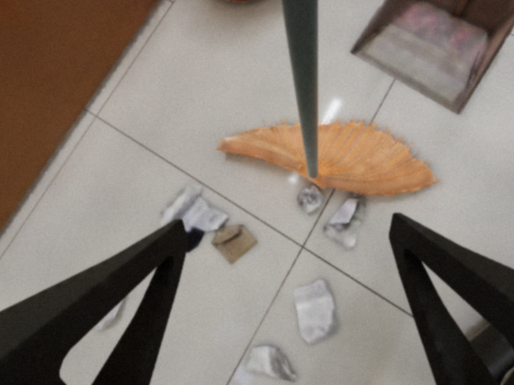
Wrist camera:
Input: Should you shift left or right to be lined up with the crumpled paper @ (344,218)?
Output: right
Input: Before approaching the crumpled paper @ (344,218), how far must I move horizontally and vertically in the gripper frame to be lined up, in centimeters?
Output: 11.1 to the right; 26.2 down
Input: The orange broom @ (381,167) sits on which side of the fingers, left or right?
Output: right
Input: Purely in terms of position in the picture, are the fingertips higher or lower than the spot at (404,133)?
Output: lower
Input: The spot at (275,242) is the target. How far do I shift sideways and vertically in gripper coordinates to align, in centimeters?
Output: 2.5 to the left; 32.5 down
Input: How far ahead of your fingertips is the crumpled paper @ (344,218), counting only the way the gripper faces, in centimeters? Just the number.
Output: 30.6
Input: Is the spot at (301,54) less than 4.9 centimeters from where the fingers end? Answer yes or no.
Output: no
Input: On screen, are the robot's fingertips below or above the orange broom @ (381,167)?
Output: below
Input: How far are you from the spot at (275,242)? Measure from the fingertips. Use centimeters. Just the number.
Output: 44.8
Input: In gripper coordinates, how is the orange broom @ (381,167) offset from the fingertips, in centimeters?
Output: 18.8 to the right; 18.0 down; 36.1 forward
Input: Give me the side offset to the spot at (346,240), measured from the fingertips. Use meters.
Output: 0.116 to the right
